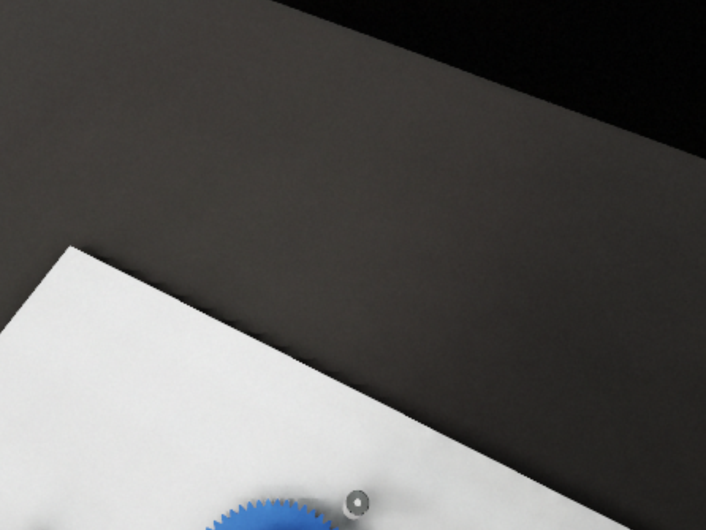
Operator: Please estimate how far the spot at (255, 182) lies from the spot at (132, 133). [mm]
Robot: The estimated distance from the spot at (132, 133) to the spot at (255, 182) is 68 mm.
Operator: The spot at (189, 65) vs the spot at (527, 477): how much deeper into the scene is the first in mm?
Robot: Measured from the camera, the spot at (189, 65) sits behind the spot at (527, 477) by 79 mm.
Operator: The spot at (255, 182) vs the spot at (148, 340), which is nearer the lens?
Robot: Out of the spot at (255, 182) and the spot at (148, 340), closest to the camera is the spot at (148, 340).
Operator: Compute the norm of the vector from the spot at (258, 155) to the spot at (148, 340). [mm]
Robot: The distance separating the spot at (258, 155) and the spot at (148, 340) is roughly 104 mm.
Operator: Now find how far the spot at (527, 477) is from the spot at (190, 238). [mm]
Robot: The straight-line distance between the spot at (190, 238) and the spot at (527, 477) is 167 mm.
Operator: Give me the depth of the spot at (258, 155). [mm]
Robot: The camera sees the spot at (258, 155) at a depth of 290 mm.
